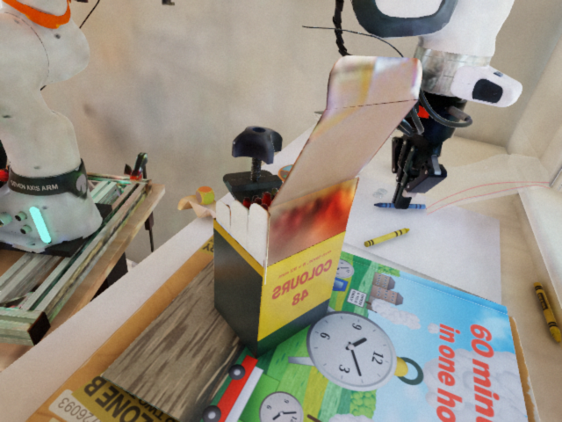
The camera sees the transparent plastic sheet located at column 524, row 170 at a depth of 21 inches.
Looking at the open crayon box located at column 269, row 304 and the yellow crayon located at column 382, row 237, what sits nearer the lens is the open crayon box.
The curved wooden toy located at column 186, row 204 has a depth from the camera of 19 inches.
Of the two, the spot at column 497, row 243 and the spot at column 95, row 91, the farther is the spot at column 95, row 91.
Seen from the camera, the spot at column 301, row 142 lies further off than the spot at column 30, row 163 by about 7 inches.
